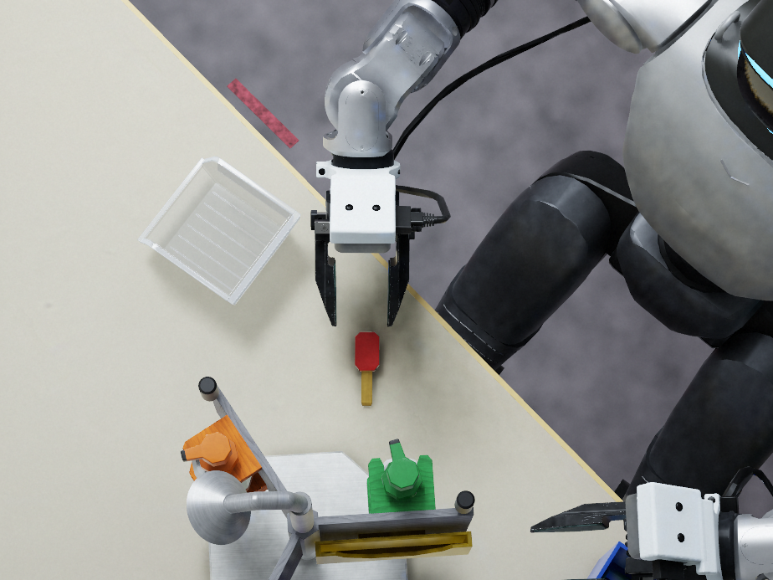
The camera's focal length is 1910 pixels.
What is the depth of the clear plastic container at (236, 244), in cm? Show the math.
Actual size ≈ 9.3 cm
Edges: (187, 273), (252, 180)
Apparent size = √((252 − 187)² + (273 − 180)²) = 113 px
Depth = focal length × actual size ÷ apparent size = 1910 × 9.3 ÷ 113 = 157.2 cm
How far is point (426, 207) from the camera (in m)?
2.425
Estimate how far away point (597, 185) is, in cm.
170.4
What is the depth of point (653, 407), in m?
2.375
